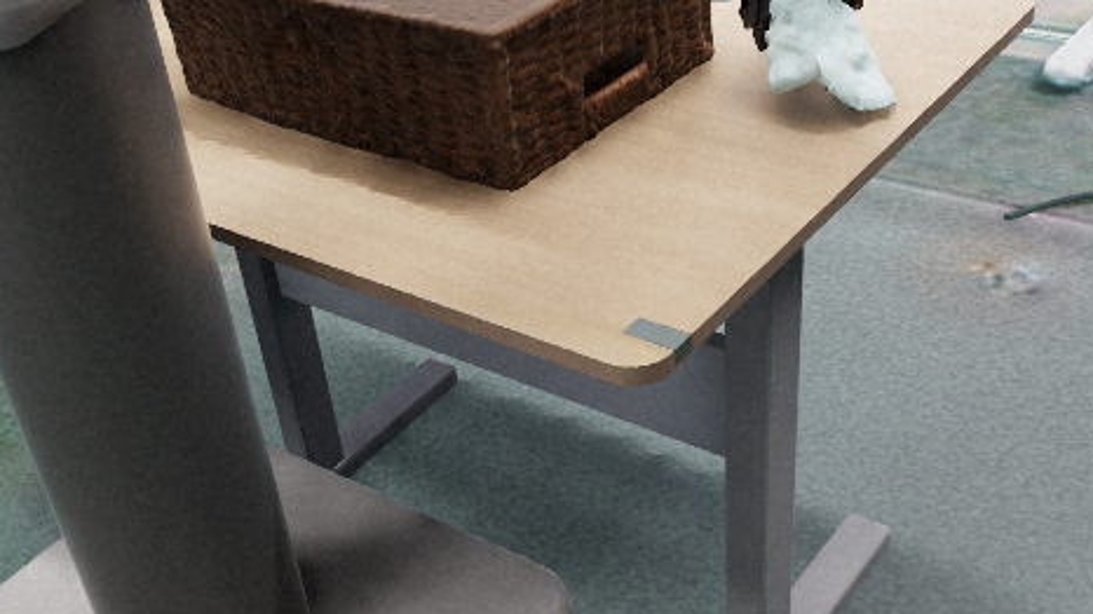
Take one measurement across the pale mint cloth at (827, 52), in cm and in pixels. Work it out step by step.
Real size ≈ 7.5 cm
Endpoints: (767, 61), (869, 46)
Size in pixels = sqrt((869 - 767)^2 + (61 - 46)^2) = 103 px
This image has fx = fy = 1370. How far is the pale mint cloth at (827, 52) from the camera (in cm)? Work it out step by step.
Depth = focal length * real size / size in pixels = 1370 * 7.5 / 103 = 99.8 cm
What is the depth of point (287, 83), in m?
1.104
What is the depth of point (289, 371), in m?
1.560
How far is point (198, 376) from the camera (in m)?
0.936
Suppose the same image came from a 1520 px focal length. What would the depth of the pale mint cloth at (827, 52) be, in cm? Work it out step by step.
Depth = focal length * real size / size in pixels = 1520 * 7.5 / 103 = 110.7 cm
